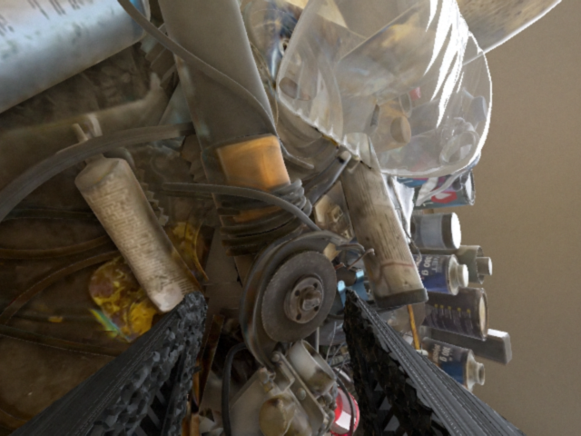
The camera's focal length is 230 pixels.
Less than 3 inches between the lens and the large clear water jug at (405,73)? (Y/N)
N
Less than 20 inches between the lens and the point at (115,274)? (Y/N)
Y
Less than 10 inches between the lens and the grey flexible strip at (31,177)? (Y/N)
Y
